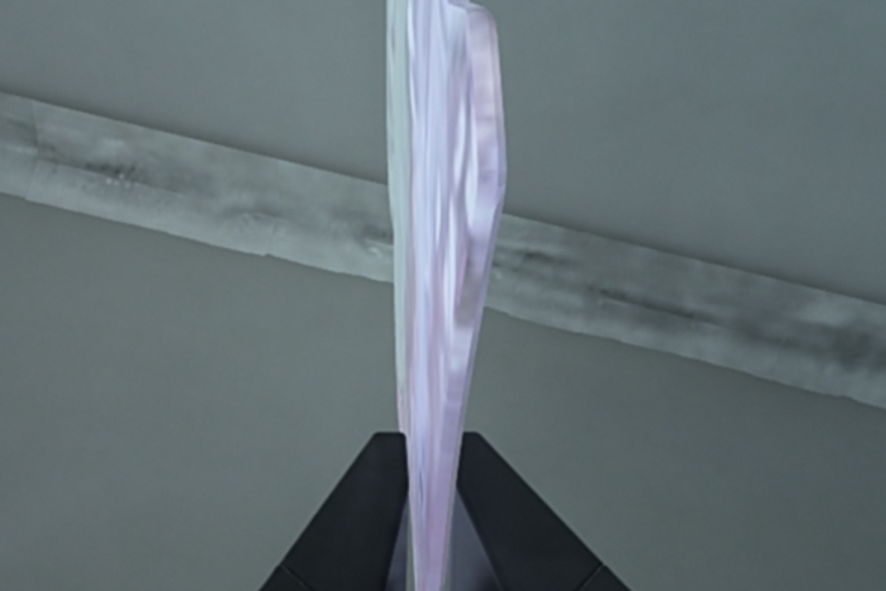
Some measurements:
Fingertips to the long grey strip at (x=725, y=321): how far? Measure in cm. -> 19.1
